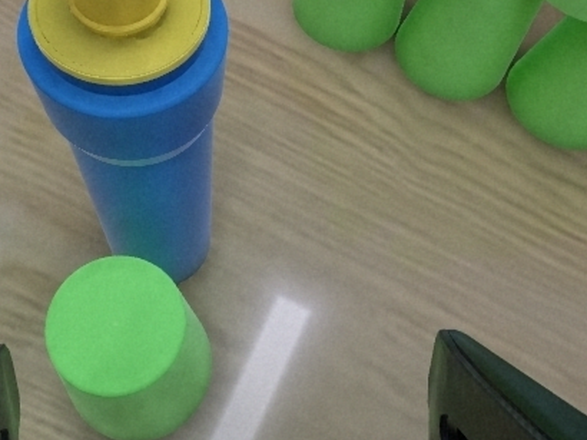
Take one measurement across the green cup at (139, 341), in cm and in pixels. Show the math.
Actual size ≈ 4.8 cm
Edges: (63, 382), (194, 313)
Apparent size = √((194 - 63)² + (382 - 313)²) = 148 px
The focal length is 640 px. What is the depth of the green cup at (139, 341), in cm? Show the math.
Depth = focal length × actual size / apparent size = 640 × 4.8 / 148 = 20.8 cm
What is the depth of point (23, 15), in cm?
15.7
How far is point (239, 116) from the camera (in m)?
0.327
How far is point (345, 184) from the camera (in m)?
0.313
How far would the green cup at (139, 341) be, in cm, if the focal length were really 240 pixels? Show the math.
Depth = focal length × actual size / apparent size = 240 × 4.8 / 148 = 7.8 cm
